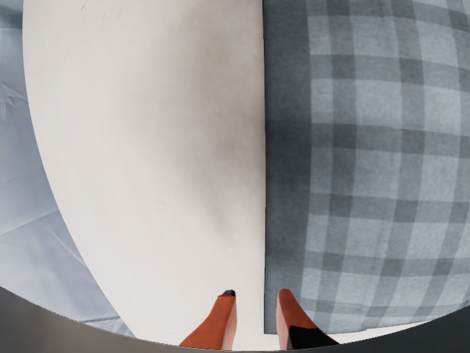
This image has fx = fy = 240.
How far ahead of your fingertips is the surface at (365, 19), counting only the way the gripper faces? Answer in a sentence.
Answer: The remaining forward travel before the fingers are even with the surface at (365, 19) is 0.5 in.
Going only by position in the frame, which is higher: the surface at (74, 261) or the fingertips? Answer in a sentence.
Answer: The surface at (74, 261) is higher in the frame.
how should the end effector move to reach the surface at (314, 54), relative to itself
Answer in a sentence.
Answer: The arm brings its fingertips to the surface at (314, 54) by translating the gripper 1.3 in right, 5.6 in up and 0.9 in forward.
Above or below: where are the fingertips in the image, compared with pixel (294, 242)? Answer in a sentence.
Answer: The fingertips appear below pixel (294, 242) in the image.
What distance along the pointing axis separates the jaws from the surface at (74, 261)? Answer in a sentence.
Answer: Looking down the gripper's axis, the fingertips are behind the surface at (74, 261) by 6.7 in.
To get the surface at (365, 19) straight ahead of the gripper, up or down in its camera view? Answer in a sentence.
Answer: As shown by the wrist cam, the gripper reaches the surface at (365, 19) in aim by moving up.
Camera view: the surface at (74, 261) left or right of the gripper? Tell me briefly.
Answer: The surface at (74, 261) is positioned to the gripper's left.
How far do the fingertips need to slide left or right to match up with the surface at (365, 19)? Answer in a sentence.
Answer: Taken left-right from the claw, the surface at (365, 19) is located 2.5 in right.
